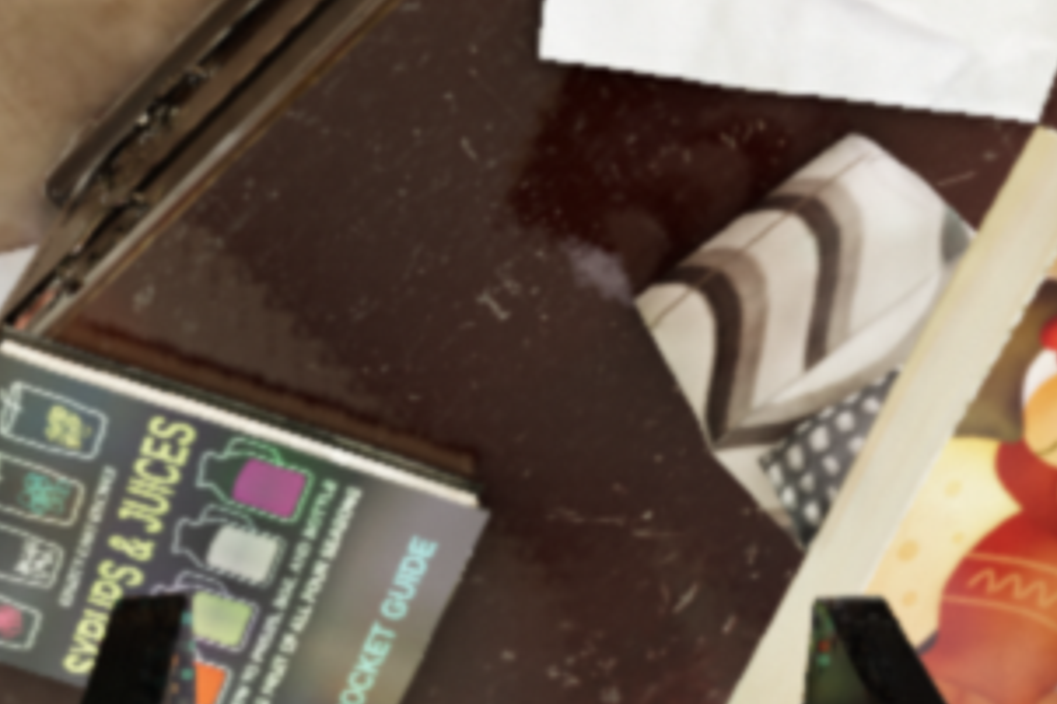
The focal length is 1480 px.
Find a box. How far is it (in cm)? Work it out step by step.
Position in the image: (764, 288)
Opposite edges: (707, 437), (944, 200)
Apparent size = sqrt((944 - 707)^2 + (437 - 200)^2) = 335 px
True size ≈ 11.5 cm
Depth = focal length * true size / apparent size = 1480 * 11.5 / 335 = 50.8 cm
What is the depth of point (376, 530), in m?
0.623
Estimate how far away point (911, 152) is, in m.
0.595
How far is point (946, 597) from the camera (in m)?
0.341
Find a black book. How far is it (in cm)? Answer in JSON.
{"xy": [295, 621], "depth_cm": 64.1}
